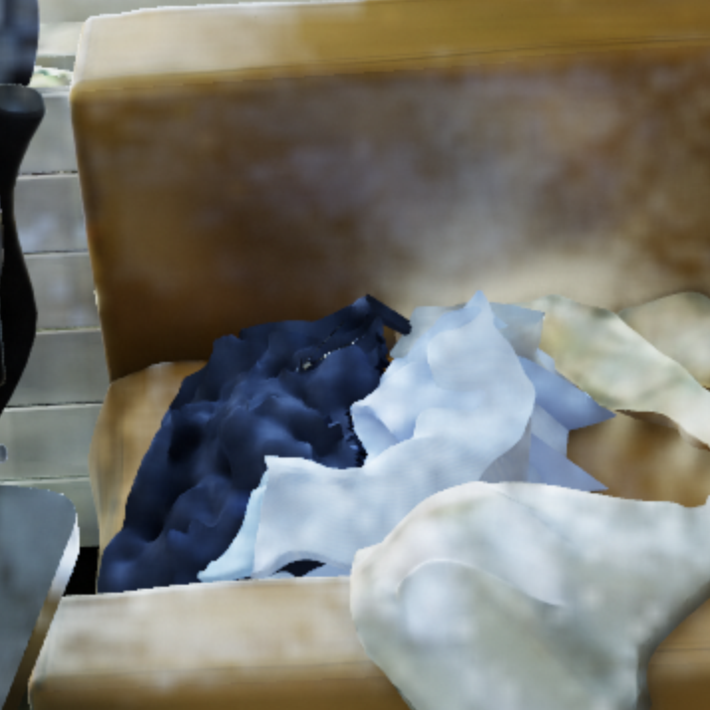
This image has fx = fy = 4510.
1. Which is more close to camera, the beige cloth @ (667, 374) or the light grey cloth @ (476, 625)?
The light grey cloth
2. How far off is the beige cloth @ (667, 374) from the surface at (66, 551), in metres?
0.7m
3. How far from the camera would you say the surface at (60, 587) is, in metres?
2.7m
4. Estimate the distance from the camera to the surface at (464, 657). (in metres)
2.7m
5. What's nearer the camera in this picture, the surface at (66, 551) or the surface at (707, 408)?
The surface at (66, 551)
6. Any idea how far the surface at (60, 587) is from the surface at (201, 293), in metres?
0.7m
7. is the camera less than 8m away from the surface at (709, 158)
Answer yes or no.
Yes
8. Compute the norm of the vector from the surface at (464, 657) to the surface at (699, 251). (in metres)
0.7m
